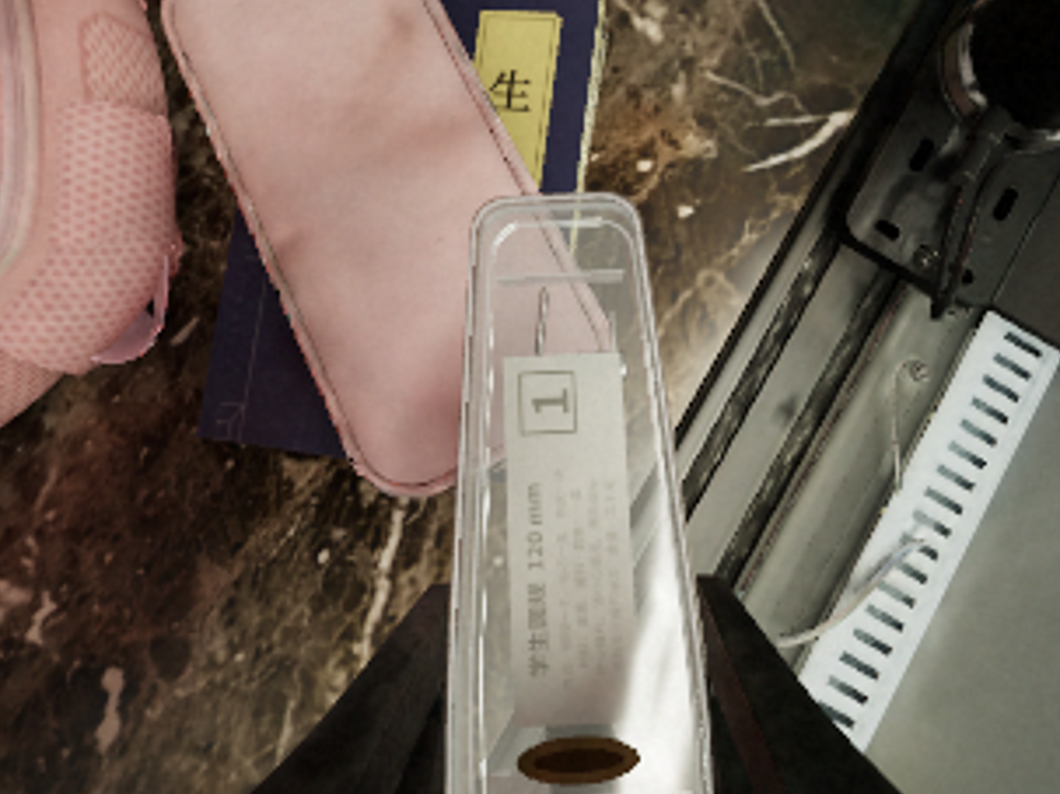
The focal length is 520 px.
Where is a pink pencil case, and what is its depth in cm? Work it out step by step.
Position in the image: (327, 173)
Edge pixels: (255, 244), (510, 133)
Apparent size = √((510 - 255)² + (244 - 133)²) = 278 px
Real size ≈ 9.0 cm
Depth = focal length × real size / apparent size = 520 × 9.0 / 278 = 16.8 cm
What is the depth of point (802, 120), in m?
0.230
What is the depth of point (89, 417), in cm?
20.7
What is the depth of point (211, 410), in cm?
19.3
